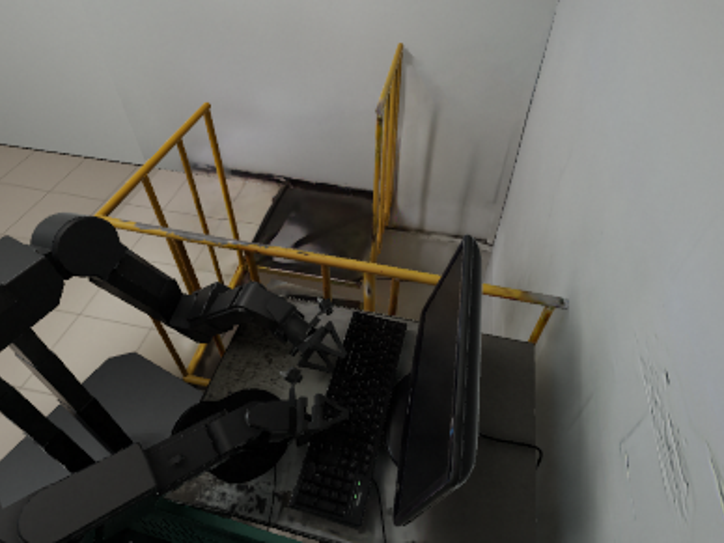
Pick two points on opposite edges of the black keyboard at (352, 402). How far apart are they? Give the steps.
True size ≈ 43.2 cm
Opposite edges: (324, 518), (375, 315)
Apparent size = √((375 - 324)² + (518 - 315)²) = 209 px
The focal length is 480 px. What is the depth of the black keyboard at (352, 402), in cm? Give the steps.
Depth = focal length · true size / apparent size = 480 · 43.2 / 209 = 99.2 cm
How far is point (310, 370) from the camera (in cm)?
112.0
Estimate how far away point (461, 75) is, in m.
2.105
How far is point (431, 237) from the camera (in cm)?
278.5
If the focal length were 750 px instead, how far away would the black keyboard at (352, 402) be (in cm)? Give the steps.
Depth = focal length · true size / apparent size = 750 · 43.2 / 209 = 155.0 cm
